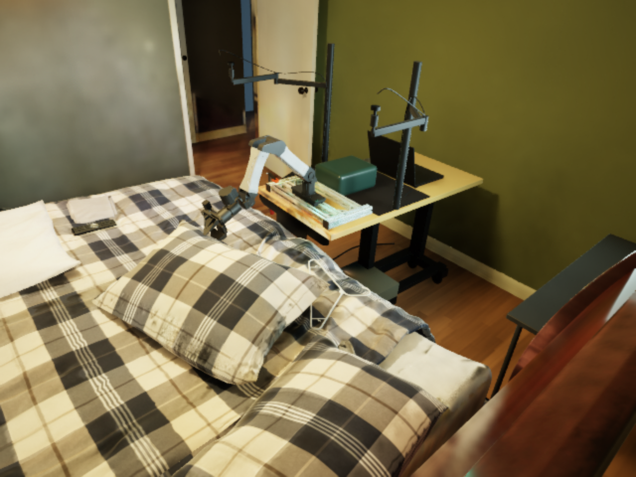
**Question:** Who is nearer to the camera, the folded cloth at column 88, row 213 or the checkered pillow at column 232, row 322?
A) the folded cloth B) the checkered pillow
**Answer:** B

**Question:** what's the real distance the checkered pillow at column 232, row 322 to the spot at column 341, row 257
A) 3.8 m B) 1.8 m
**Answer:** B

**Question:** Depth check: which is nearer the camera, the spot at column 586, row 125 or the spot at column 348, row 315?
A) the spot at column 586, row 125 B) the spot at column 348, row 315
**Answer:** B

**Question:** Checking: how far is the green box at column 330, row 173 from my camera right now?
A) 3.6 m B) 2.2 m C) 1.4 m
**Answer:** B

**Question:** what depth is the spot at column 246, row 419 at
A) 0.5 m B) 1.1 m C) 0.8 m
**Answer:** B

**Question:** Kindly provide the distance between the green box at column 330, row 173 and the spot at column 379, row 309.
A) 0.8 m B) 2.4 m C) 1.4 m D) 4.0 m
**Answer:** A

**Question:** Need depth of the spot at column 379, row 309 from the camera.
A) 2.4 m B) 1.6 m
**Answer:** B

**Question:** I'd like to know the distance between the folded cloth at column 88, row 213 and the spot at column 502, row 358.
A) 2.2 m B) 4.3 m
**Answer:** A

